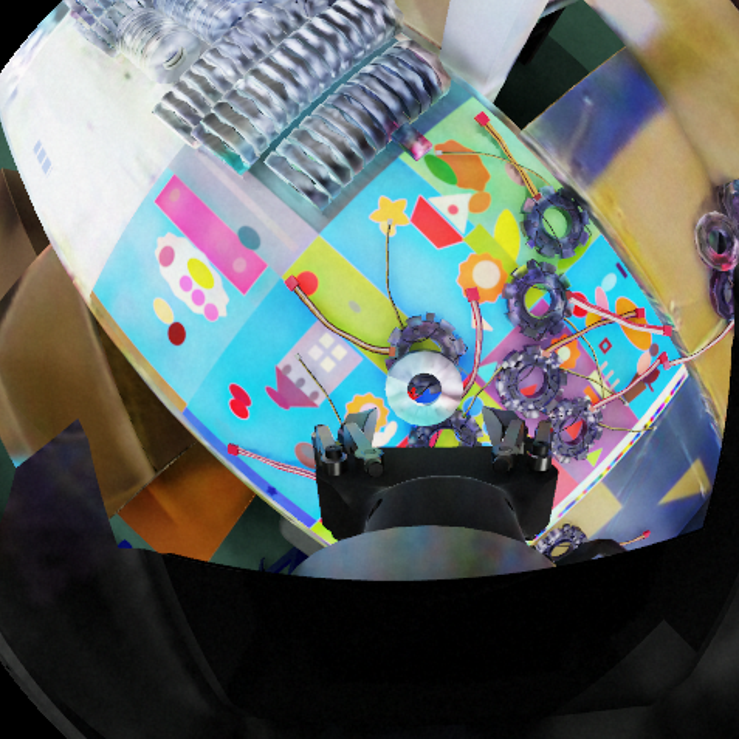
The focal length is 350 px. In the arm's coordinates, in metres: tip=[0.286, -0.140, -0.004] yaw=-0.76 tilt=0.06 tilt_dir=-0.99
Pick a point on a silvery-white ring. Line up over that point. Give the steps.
Silvery-white ring: pixel (414, 358)
Going straight down, the gripper lands at: (424, 390)
Gap right in the image ≈ -0.009 m
Gap up in the image ≈ 0.031 m
Image right, in the arm's axes = (cos(yaw), sin(yaw)) = (cos(-0.76), sin(-0.76)) = (0.725, -0.689)
Image up, in the arm's axes = (-sin(yaw), cos(yaw)) = (0.689, 0.725)
Move = gap right · image right + gap up · image up = -0.009 · (0.725, -0.689) + 0.031 · (0.689, 0.725) = (0.015, 0.029) m
New position = tip + move = (0.286, -0.140) + (0.015, 0.029) = (0.301, -0.111) m
Distance to move = √(0.015² + 0.029²) = 0.033 m
Lined up before moving (within 0.02 m)? 0.033 ≥ 0.02, so no
